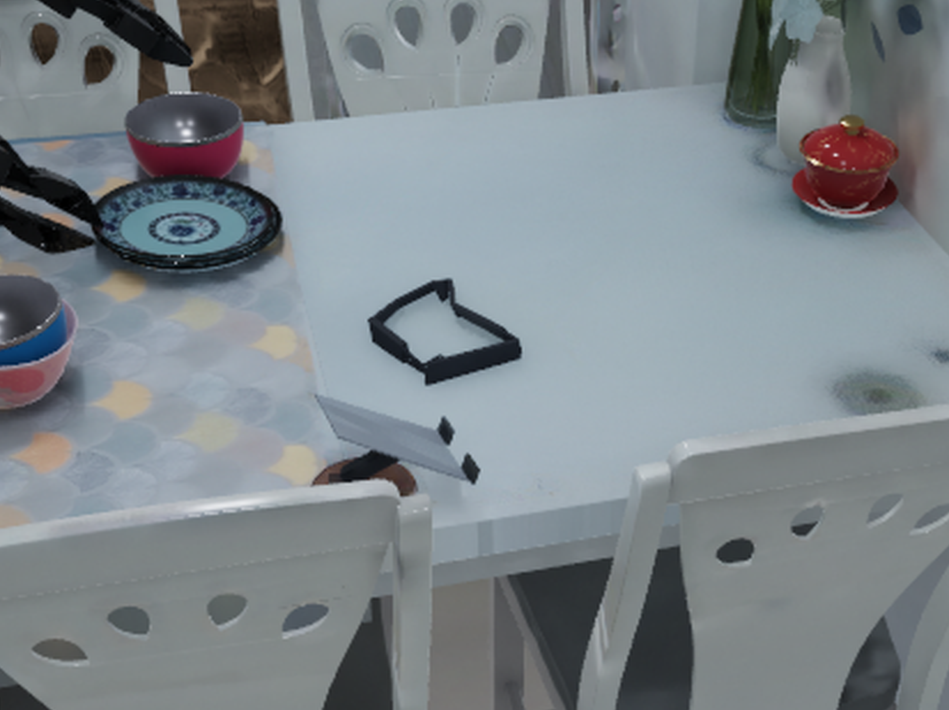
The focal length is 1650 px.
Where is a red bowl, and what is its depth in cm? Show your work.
Position in the image: (205, 150)
Endpoints: (126, 132), (243, 136)
Apparent span = sqrt((243 - 126)**2 + (136 - 132)**2) = 117 px
Actual span ~ 11.9 cm
Distance = focal length * actual span / apparent span = 1650 * 11.9 / 117 = 167.8 cm
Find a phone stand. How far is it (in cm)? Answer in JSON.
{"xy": [384, 453], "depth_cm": 135.8}
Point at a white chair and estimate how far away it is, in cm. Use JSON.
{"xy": [718, 658], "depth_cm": 154.4}
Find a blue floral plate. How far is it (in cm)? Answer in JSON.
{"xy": [182, 201], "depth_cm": 174.0}
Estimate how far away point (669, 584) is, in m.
1.80
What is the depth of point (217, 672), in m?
1.31
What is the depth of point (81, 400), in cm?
148.8
